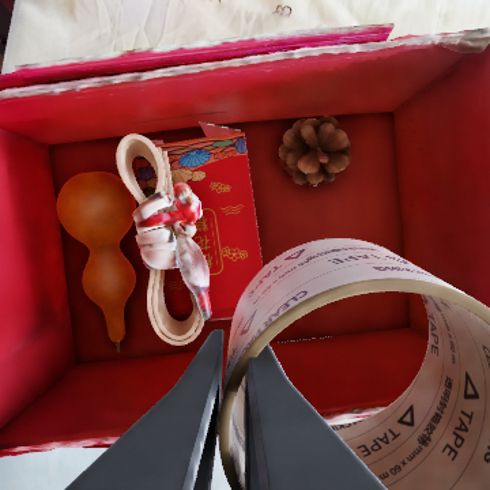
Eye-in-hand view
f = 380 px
The brown pine cone seen at (309, 161) is how far from the white tape roll seen at (459, 395)? No need to be exact. Say it as you would aloud.
eighteen centimetres

Is the breadth of the brown pine cone smaller than 9 centimetres? Return a boolean.
true

